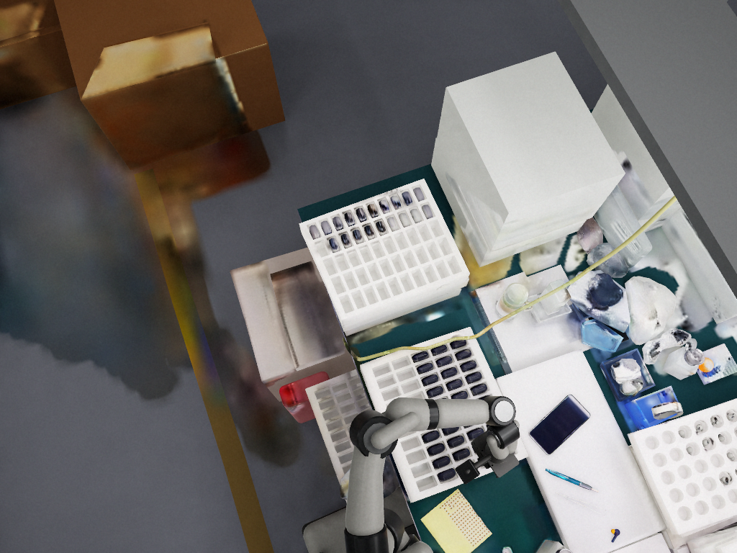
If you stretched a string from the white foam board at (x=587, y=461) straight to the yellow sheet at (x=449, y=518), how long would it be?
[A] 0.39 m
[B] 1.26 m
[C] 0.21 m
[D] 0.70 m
[A]
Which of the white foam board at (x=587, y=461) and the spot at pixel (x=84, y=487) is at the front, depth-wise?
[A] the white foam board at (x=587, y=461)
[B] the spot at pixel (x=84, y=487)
[A]
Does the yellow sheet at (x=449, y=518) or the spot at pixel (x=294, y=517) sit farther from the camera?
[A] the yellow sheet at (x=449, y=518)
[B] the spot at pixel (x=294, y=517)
[B]
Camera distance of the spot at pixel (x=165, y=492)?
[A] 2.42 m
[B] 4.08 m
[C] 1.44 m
[A]
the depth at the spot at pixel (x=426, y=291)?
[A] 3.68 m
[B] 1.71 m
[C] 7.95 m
[B]
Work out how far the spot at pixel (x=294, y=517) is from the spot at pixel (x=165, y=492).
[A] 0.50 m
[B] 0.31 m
[A]
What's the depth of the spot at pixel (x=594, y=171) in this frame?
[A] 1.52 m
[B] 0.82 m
[A]
